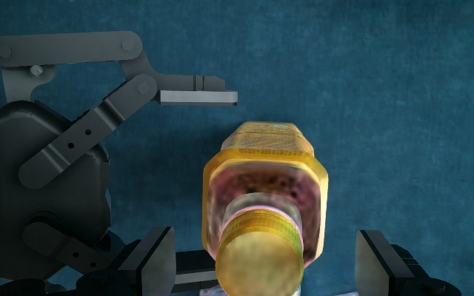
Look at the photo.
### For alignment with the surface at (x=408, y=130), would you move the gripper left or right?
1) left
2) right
2

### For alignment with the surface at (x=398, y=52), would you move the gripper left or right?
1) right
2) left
1

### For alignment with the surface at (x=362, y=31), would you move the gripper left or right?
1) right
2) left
1

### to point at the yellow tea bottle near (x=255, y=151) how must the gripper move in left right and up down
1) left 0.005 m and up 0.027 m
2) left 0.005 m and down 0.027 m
1

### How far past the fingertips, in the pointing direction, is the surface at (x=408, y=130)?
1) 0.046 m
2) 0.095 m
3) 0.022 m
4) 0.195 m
4

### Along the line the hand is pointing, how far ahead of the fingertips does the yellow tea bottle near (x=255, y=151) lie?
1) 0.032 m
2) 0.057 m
2

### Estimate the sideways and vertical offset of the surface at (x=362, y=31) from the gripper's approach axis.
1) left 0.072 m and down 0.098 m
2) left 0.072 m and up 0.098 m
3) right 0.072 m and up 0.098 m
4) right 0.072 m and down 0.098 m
3

